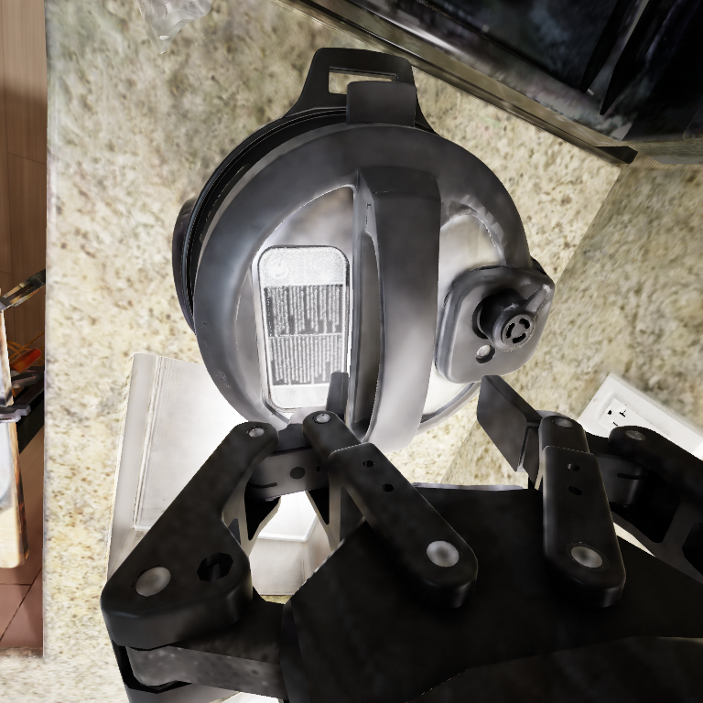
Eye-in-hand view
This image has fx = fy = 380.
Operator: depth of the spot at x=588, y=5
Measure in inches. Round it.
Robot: Close to 13 inches.
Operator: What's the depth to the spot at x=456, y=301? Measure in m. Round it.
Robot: It's roughly 0.22 metres from the lens.
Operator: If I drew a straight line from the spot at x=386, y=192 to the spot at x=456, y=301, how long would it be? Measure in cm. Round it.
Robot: The distance is about 8 centimetres.
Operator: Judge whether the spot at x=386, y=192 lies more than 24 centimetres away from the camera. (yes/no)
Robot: No
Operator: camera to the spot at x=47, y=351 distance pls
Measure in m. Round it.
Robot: Estimated at 0.45 metres.
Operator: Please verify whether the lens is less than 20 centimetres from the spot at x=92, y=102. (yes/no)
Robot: No
